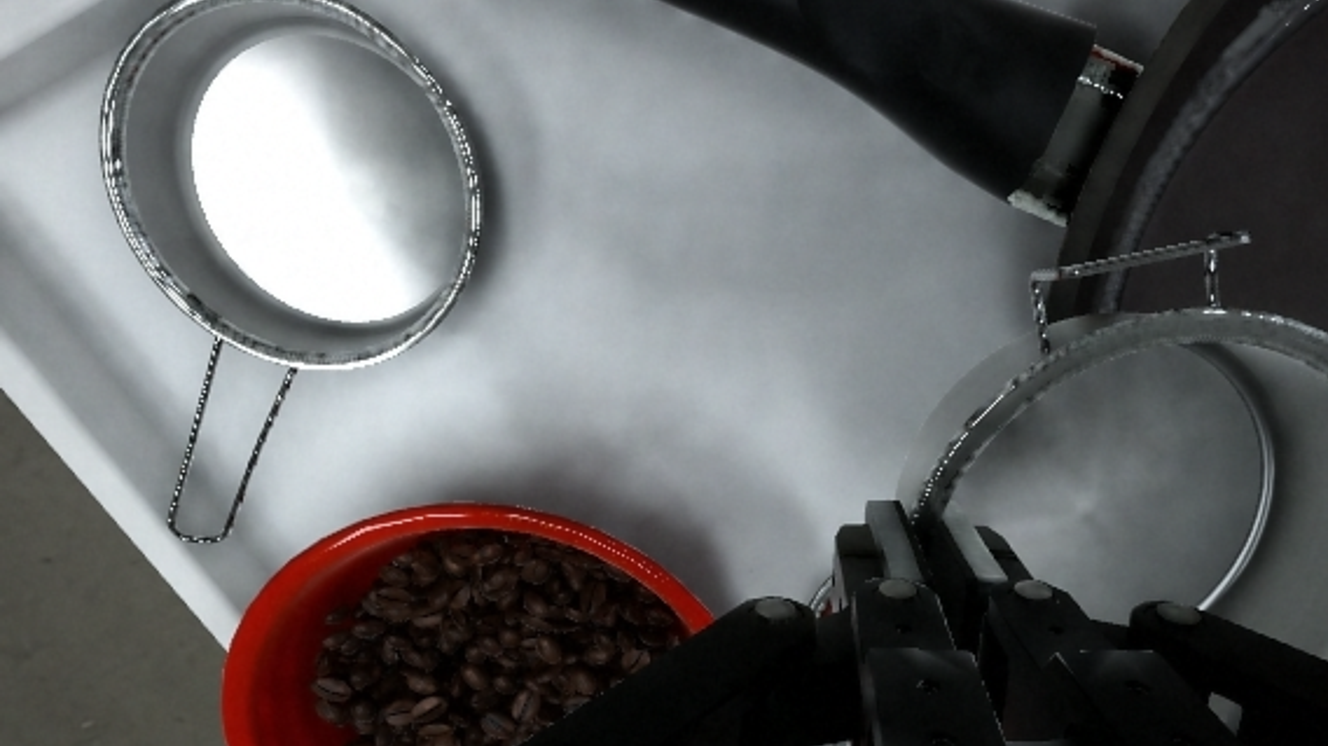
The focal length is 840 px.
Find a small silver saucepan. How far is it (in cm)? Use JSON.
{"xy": [274, 106], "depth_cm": 23.8}
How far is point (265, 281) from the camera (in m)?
0.256
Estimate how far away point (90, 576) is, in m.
1.112
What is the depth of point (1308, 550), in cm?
17.8
